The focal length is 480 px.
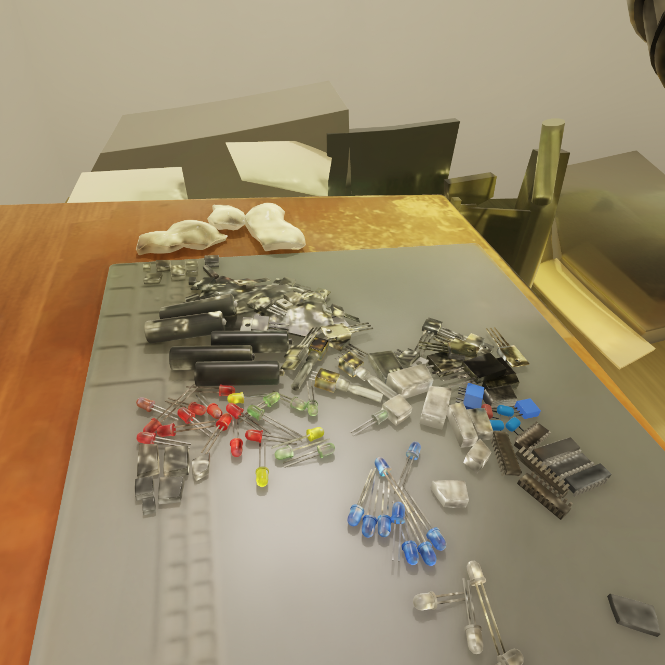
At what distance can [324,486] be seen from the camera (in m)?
0.23

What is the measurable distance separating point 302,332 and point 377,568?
0.15 m

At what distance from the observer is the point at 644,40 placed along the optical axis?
0.10 metres

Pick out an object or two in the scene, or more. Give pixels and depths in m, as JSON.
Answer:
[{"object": "cream rectangular strip", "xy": [575, 310], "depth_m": 1.245}, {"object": "clear led", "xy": [471, 568], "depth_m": 0.197}, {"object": "whitish block", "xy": [478, 459], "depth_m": 0.238}]

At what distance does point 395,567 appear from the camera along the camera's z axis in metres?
0.20

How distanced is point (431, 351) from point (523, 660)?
0.571 ft

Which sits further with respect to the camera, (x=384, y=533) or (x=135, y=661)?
(x=384, y=533)

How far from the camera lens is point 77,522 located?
0.673ft

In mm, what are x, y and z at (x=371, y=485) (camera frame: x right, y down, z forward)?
(18, 73, 230)

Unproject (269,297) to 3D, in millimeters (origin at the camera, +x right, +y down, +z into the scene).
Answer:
(-43, -24, 332)

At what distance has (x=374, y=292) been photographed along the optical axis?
361 mm

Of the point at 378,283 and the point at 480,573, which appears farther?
the point at 378,283

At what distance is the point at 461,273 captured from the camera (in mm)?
393

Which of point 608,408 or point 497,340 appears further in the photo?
point 497,340

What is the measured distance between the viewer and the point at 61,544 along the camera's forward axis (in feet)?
0.65

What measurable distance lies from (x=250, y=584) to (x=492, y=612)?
0.311 ft

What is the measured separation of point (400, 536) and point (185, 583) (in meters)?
0.09

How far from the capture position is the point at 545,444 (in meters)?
0.26
